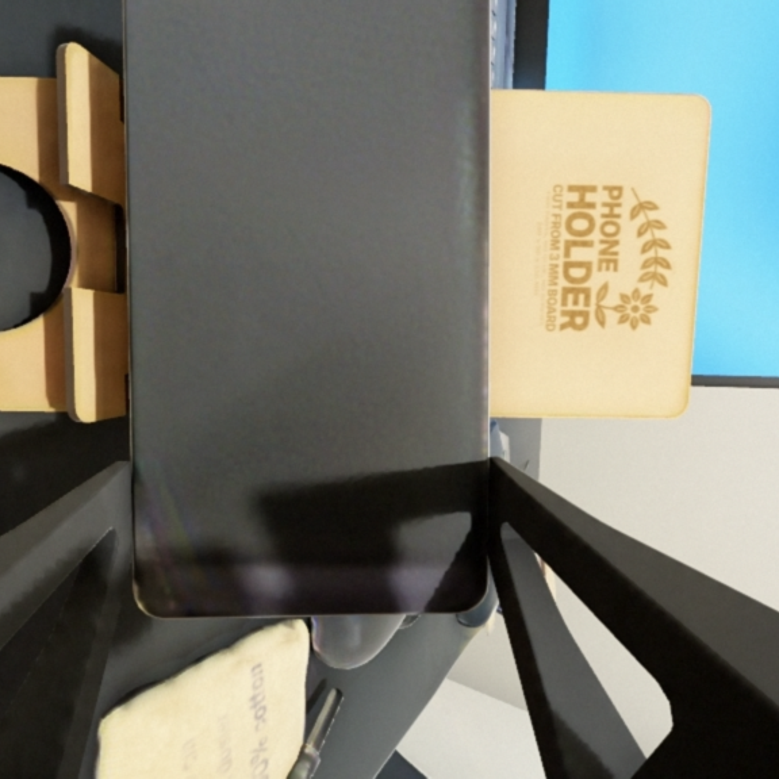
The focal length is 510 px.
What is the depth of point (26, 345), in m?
0.140
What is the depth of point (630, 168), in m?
0.139
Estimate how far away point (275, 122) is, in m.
0.106
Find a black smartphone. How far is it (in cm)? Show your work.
Position in the image: (361, 311)
Endpoints: (128, 309), (489, 309)
Apparent size = 489 − 128 = 361 px
Real size ≈ 7.7 cm
Depth = focal length × real size ÷ apparent size = 510 × 7.7 ÷ 361 = 10.9 cm
